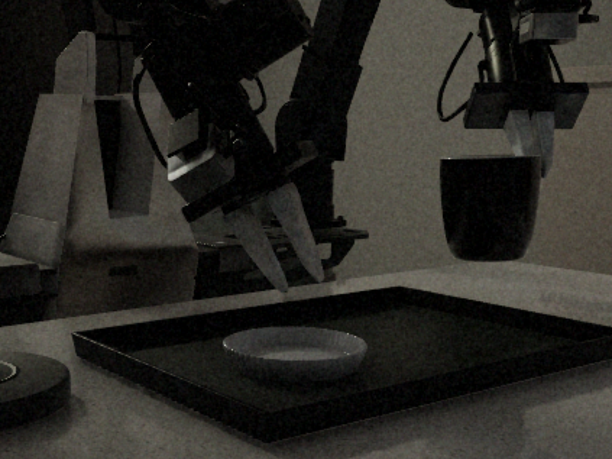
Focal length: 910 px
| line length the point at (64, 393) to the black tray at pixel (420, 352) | 11.0 inches |
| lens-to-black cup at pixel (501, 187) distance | 33.7 inches |
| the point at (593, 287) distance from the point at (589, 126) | 49.6 inches |
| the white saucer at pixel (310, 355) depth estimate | 26.2 inches |
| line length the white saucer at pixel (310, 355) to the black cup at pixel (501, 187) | 11.3 inches |
